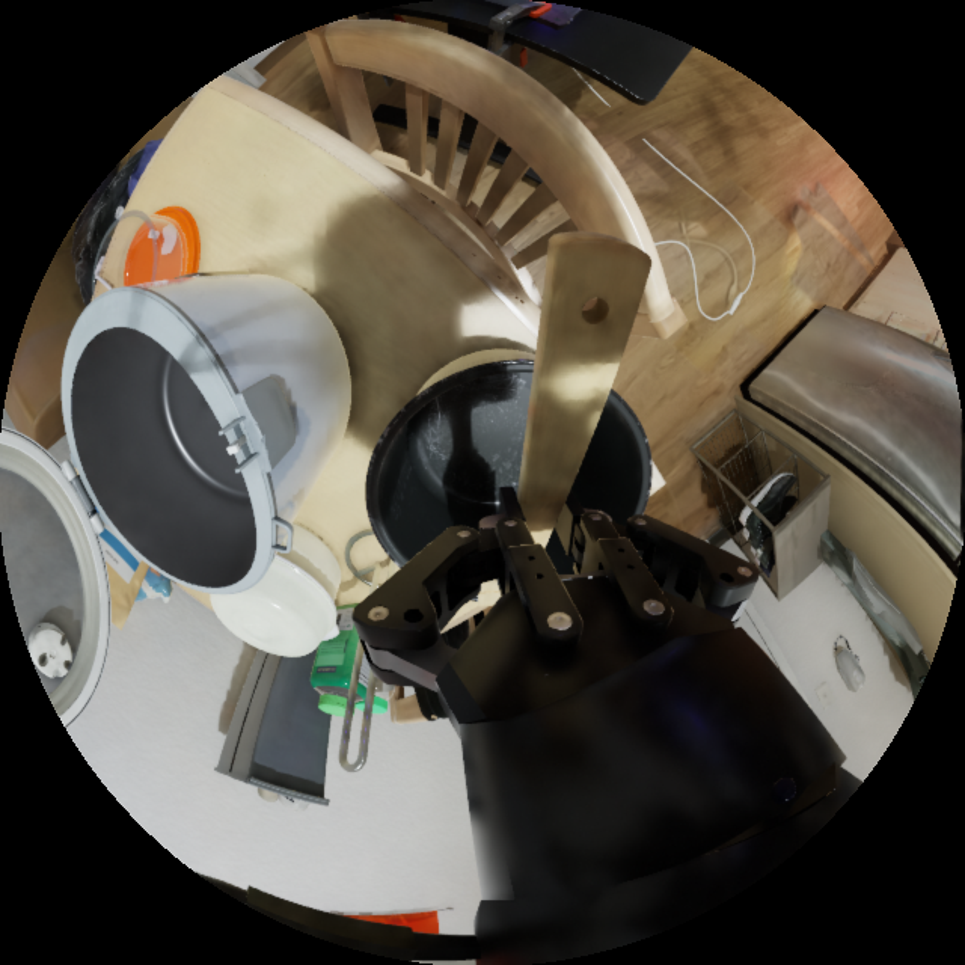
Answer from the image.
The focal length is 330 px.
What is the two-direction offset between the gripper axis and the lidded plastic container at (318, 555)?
Left by 24.9 cm, down by 18.3 cm
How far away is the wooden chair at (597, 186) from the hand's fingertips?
23.8 cm
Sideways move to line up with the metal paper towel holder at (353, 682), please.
Left by 17.1 cm
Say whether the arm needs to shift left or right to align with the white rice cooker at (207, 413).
Left
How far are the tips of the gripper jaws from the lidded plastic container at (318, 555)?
37.8 cm
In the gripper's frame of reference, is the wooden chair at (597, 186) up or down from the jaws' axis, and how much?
Up by 21.6 cm
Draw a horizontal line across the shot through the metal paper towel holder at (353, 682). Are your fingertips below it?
No
